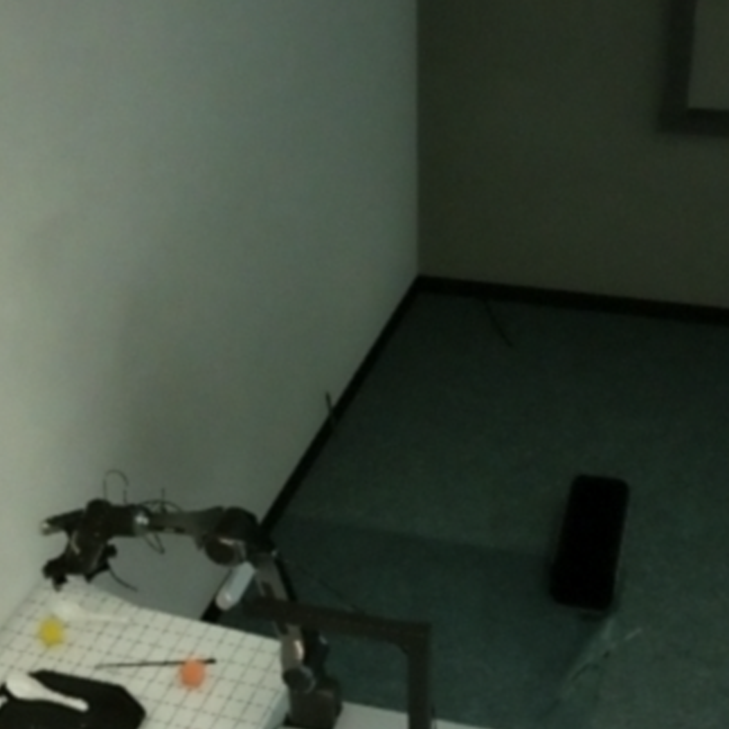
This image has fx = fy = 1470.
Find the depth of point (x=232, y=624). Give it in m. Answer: 4.07
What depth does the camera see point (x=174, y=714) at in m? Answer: 2.70
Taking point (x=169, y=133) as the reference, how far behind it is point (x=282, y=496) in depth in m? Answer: 1.12
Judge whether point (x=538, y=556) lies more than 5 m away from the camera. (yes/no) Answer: no
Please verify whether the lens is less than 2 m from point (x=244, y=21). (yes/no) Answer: no
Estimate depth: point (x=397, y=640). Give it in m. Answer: 2.12
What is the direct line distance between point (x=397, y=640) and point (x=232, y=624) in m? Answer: 2.02
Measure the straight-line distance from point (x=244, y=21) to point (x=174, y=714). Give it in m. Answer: 1.84
